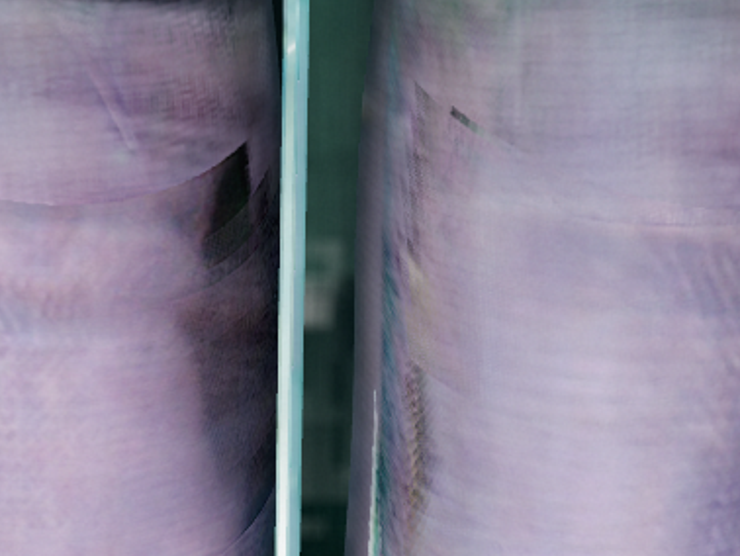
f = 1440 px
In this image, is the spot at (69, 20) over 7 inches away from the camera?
No.

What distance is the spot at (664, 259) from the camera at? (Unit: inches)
5.1 inches.

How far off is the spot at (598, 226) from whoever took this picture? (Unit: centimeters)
12.8 centimeters.

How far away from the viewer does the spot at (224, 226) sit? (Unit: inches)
5.8 inches.

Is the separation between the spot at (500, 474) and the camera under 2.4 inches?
No.

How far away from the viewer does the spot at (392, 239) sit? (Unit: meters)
0.140 meters.

